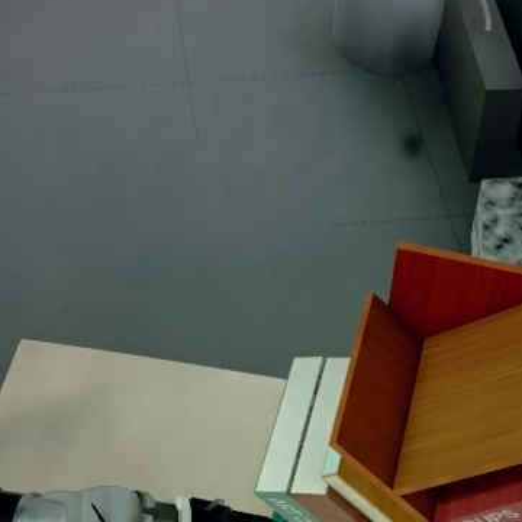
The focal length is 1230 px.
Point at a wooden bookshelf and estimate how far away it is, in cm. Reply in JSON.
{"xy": [493, 353], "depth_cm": 110.2}
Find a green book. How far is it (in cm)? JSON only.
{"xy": [290, 427], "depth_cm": 118.2}
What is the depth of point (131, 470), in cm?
163.8
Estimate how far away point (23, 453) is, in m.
1.652
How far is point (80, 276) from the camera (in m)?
2.904
